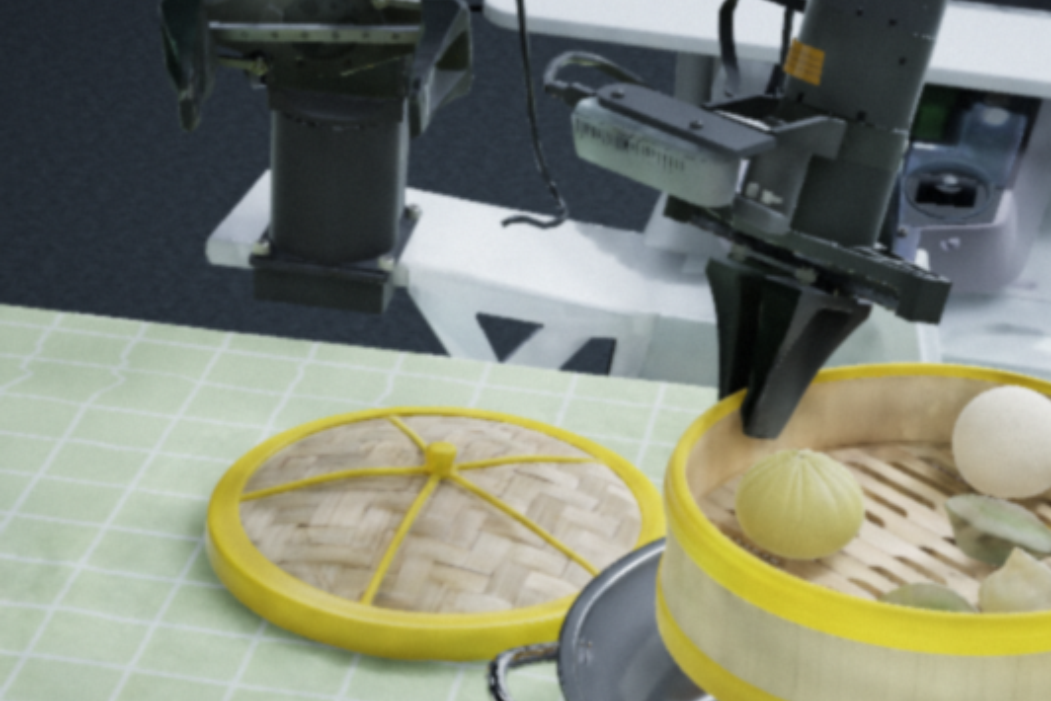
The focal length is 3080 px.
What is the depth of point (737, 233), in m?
1.289
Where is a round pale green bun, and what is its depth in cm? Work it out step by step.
Position in the image: (801, 494)
Endpoints: (734, 503), (864, 503)
Span in pixels = 864 - 734 = 130 px
Actual span: about 5.2 cm
Depth = focal length * actual span / span in pixels = 3080 * 5.2 / 130 = 123.2 cm
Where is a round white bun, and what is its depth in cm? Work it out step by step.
Position in the image: (1016, 463)
Endpoints: (1012, 387), (1012, 497)
Span in pixels = 497 - 387 = 110 px
Actual span: about 4.6 cm
Depth = focal length * actual span / span in pixels = 3080 * 4.6 / 110 = 128.8 cm
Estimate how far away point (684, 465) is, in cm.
123.2
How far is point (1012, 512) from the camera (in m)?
1.252
